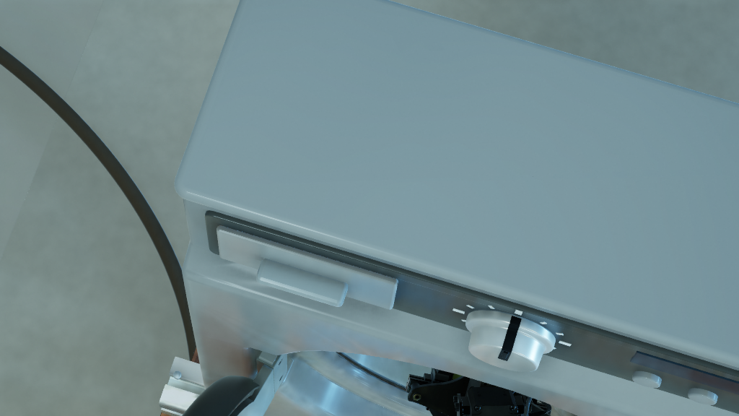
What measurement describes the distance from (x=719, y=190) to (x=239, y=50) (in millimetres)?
268

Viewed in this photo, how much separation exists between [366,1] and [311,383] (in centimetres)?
36.6

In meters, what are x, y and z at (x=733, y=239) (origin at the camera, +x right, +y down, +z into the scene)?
(0.192, 0.017, 0.934)

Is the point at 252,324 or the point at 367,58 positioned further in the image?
the point at 252,324

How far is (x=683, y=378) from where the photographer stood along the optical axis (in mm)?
963

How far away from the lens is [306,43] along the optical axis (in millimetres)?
960

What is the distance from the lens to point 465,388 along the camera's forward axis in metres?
1.18

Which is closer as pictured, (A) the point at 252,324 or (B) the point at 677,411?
(B) the point at 677,411

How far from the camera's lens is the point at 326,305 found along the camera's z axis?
101.5cm

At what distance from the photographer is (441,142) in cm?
94.5

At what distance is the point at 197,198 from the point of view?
93.1 cm

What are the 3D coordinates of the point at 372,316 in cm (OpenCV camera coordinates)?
(0.2, 6.2, 101.4)

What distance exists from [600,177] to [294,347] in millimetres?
251

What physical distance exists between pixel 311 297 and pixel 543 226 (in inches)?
5.29

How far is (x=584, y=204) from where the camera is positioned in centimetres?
93.7

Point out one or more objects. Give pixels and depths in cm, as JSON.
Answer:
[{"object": "washing machine soap drawer", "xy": [328, 275], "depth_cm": 96.8}, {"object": "washing machine dial", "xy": [493, 340], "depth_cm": 94.9}]

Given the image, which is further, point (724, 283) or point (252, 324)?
point (252, 324)

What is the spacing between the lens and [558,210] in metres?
0.94
